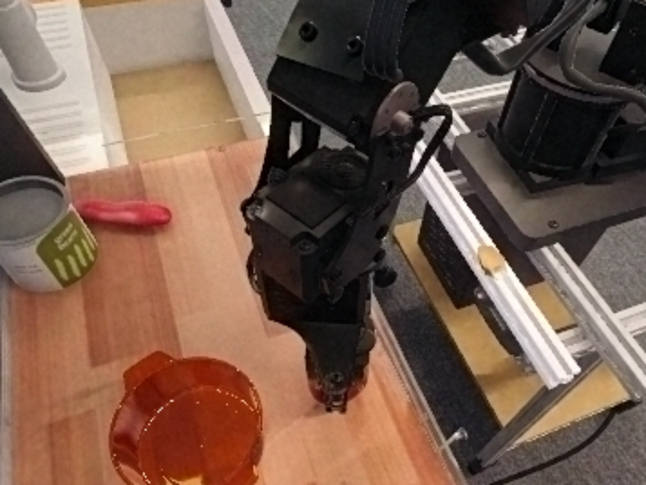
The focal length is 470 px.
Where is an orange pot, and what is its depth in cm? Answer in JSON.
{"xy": [190, 420], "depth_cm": 30.4}
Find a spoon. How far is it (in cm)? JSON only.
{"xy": [156, 212], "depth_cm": 38.2}
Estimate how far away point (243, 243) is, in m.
0.386
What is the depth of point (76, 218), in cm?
34.3
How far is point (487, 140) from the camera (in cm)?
44.3
